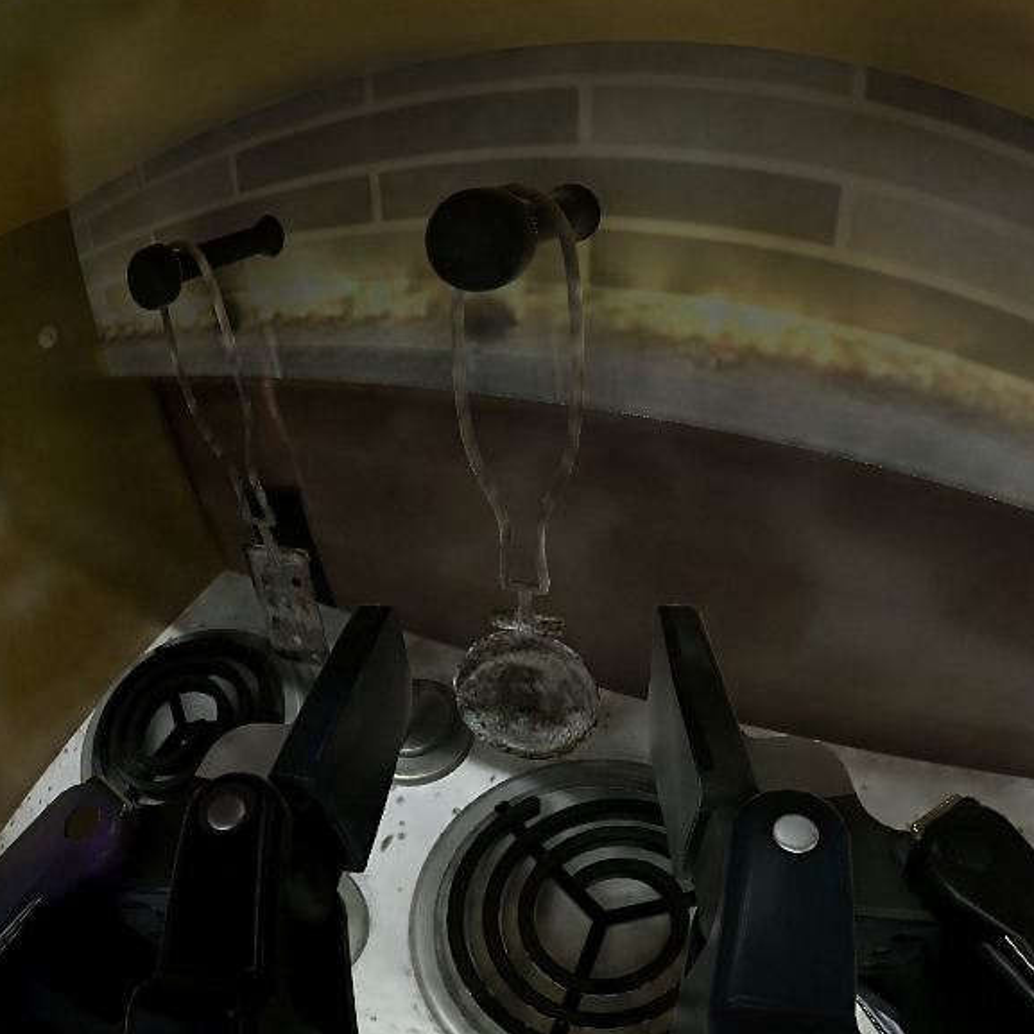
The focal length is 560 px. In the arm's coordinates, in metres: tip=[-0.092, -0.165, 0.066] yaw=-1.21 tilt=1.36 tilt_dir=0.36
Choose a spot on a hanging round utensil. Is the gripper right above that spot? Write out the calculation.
Hanging round utensil: pixel (513, 712)
Where the gripper would land: (545, 867)
Offset right in the image ≈ -0.010 m
Offset up in the image ≈ 0.036 m
Image right, in the arm's axes = (cos(yaw), sin(yaw)) = (cos(-1.21), sin(-1.21)) = (0.353, -0.936)
Image up, in the arm's axes = (-sin(yaw), cos(yaw)) = (0.936, 0.353)
Move = offset right × image right + offset up × image up = -0.010 × (0.353, -0.936) + 0.036 × (0.936, 0.353) = (0.030, 0.022) m
Target = tip + move = (-0.092, -0.165) + (0.030, 0.022) = (-0.062, -0.143) m
Length of the move = √(0.030² + 0.022²) = 0.037 m
Lined up (within 0.02 m)? 0.037 ≥ 0.02, so no
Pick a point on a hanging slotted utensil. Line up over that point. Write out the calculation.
Hanging slotted utensil: pixel (284, 558)
Where the gripper would land: (545, 867)
Offset right in the image ≈ -0.088 m
Offset up in the image ≈ 0.069 m
Image right, in the arm's axes = (cos(yaw), sin(yaw)) = (cos(-1.21), sin(-1.21)) = (0.353, -0.936)
Image up, in the arm's axes = (-sin(yaw), cos(yaw)) = (0.936, 0.353)
Move = offset right × image right + offset up × image up = -0.088 × (0.353, -0.936) + 0.069 × (0.936, 0.353) = (0.034, 0.107) m
Target = tip + move = (-0.092, -0.165) + (0.034, 0.107) = (-0.058, -0.058) m
Length of the move = √(0.034² + 0.107²) = 0.112 m
Lined up before moving (within 0.02 m)? 0.112 ≥ 0.02, so no
